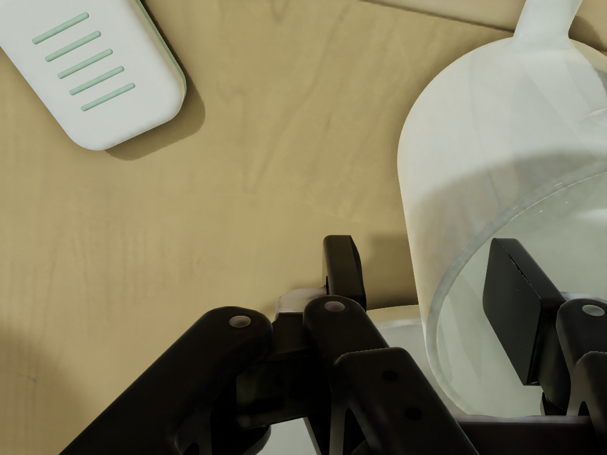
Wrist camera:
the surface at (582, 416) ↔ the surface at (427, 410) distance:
1 in.
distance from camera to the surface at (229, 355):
4 in.
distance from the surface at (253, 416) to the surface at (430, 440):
2 in.
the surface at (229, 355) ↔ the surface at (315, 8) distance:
5 in.
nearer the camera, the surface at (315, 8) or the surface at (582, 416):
The surface at (582, 416).
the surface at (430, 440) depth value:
3 in.
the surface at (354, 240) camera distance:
10 in.
